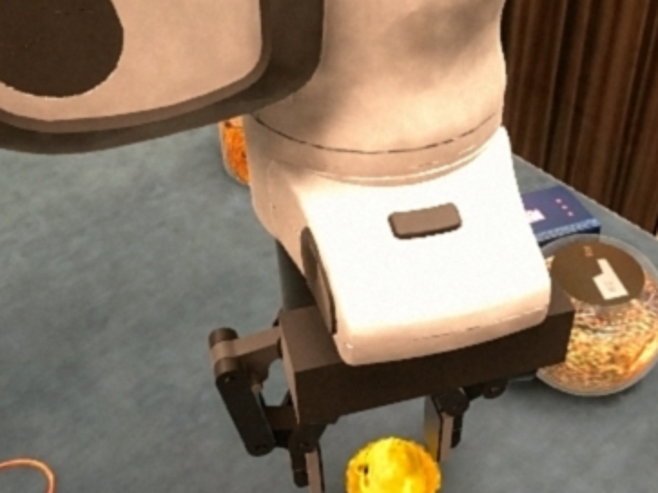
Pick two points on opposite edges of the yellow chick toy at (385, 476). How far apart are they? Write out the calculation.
Actual size ≈ 3.2 cm
Edge pixels: (360, 480), (423, 471)
Size in the image = √((423 − 360)² + (480 − 471)²) = 64 px
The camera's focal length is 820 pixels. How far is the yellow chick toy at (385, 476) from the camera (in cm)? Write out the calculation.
Distance from the camera = focal length × actual size / size in the image = 820 × 3.2 / 64 = 41.0 cm
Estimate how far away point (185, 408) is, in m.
0.478
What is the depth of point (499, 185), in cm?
25.4
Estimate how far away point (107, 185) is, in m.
0.637
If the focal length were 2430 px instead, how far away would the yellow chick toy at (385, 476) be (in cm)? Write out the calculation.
Distance from the camera = focal length × actual size / size in the image = 2430 × 3.2 / 64 = 121.5 cm
